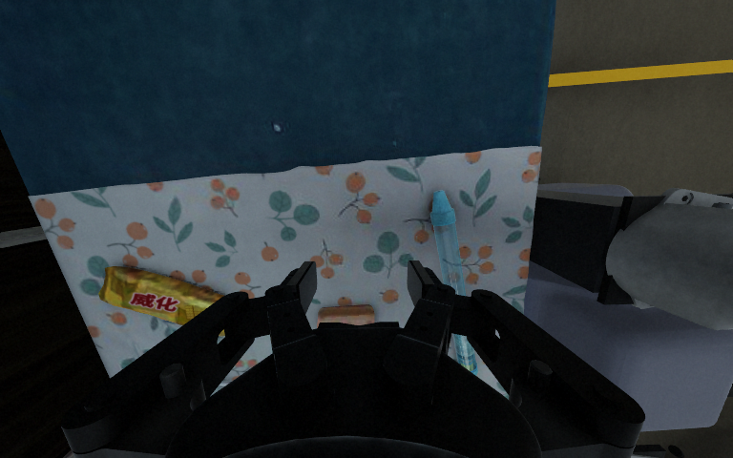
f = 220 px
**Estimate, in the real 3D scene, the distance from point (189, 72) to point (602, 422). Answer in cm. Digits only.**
42.4

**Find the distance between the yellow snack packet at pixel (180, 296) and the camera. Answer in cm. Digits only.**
31.5

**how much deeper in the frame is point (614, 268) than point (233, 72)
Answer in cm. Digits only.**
5.5

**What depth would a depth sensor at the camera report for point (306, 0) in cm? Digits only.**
25.2

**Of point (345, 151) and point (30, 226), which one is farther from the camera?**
point (30, 226)

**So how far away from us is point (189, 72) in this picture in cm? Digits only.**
26.8

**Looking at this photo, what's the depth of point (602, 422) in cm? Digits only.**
5.0

